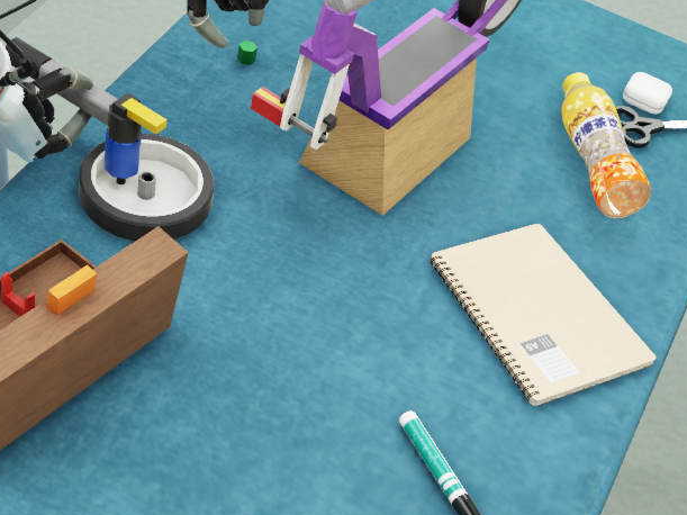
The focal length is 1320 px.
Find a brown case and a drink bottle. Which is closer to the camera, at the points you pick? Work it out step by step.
Brown case: at (34, 346), depth ≈ 108.4 cm
Drink bottle: at (605, 134), depth ≈ 150.7 cm
Depths: 108.4 < 150.7
Answer: brown case
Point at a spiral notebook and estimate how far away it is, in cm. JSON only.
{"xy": [547, 357], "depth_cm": 133.1}
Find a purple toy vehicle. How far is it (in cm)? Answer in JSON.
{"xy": [386, 118], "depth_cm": 135.3}
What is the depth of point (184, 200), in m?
1.40
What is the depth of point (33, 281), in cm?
129.2
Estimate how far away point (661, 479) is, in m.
2.30
